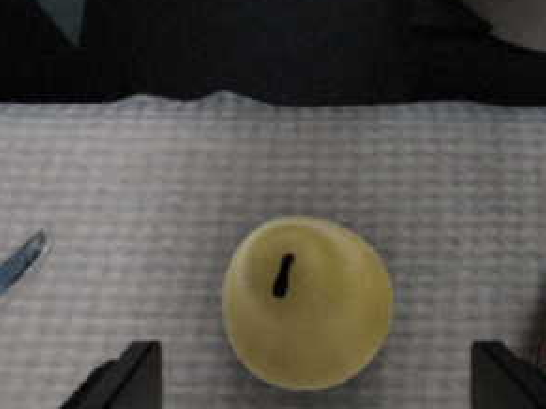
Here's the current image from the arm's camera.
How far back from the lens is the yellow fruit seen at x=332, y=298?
Approximately 17 cm.
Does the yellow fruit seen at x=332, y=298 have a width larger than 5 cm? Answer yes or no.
Yes
